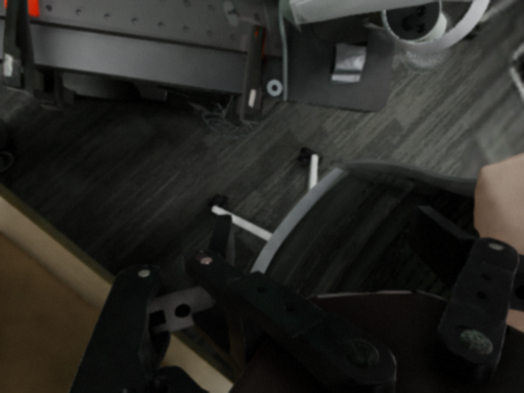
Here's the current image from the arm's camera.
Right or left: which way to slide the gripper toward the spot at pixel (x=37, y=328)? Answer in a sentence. Aligning the TCP with the spot at pixel (x=37, y=328) requires a shift to the left.
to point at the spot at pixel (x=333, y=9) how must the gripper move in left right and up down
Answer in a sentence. Pointing the fingers straight at the spot at pixel (x=333, y=9) calls for a shift of 38mm to the right and 114mm up.
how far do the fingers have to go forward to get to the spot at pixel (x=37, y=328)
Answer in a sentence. Along the tool axis, the spot at pixel (x=37, y=328) sits beyond the tool tip by 106mm.
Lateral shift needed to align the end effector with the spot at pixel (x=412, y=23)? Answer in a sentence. Compared with the fingertips, the spot at pixel (x=412, y=23) sits off to the side by 143mm to the right.
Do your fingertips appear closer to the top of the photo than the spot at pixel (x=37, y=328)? Yes.
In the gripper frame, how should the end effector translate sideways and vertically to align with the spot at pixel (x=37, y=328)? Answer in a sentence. The sideways and vertical offset from the gripper's axis to the spot at pixel (x=37, y=328) is 235mm to the left and 159mm down.
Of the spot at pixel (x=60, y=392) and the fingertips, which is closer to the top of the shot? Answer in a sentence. The fingertips are closer to the top edge than the spot at pixel (x=60, y=392).
